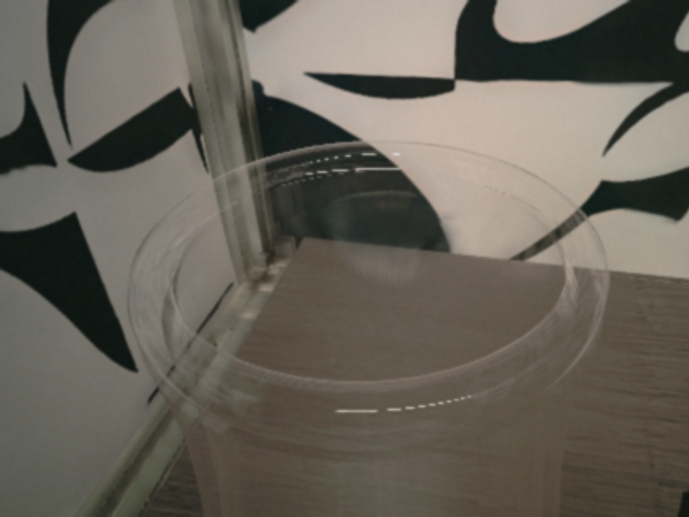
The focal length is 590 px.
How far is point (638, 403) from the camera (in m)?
0.313
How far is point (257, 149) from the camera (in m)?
0.432
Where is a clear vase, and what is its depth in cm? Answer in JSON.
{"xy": [298, 367], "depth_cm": 13.2}
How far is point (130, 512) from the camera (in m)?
0.275
